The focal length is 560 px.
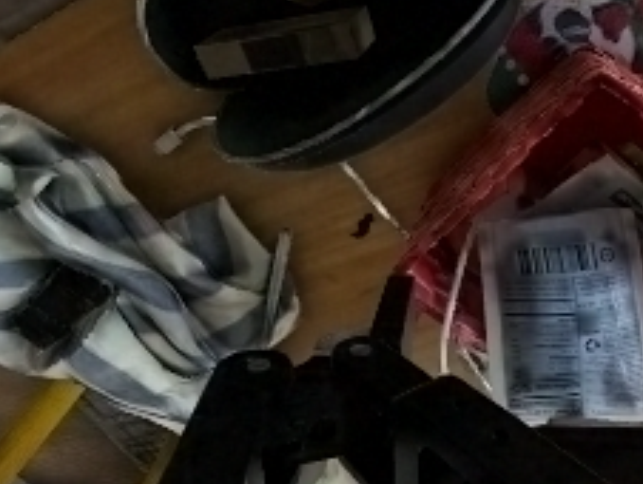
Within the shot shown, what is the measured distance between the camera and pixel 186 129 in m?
0.33

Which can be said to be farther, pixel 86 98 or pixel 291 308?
pixel 291 308

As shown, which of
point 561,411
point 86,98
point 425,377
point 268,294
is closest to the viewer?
point 425,377

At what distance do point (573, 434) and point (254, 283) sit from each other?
28.8 cm

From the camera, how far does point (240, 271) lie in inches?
14.30

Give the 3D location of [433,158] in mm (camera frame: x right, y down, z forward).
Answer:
(64, -46, 300)

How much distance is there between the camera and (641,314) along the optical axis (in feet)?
0.76

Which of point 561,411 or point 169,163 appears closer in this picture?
point 561,411

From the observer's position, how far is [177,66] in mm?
283

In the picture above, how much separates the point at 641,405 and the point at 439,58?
183 millimetres

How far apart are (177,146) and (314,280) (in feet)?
0.36

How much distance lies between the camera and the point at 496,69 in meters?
0.26

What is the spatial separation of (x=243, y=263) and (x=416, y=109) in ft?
0.58

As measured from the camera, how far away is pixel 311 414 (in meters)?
0.11

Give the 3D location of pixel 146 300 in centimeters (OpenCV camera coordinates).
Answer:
(-9.2, 3.5, 35.6)

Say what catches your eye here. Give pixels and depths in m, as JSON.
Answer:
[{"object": "block", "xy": [237, 46], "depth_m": 0.259}]

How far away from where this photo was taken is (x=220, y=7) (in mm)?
281

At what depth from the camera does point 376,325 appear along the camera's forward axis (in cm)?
12.6
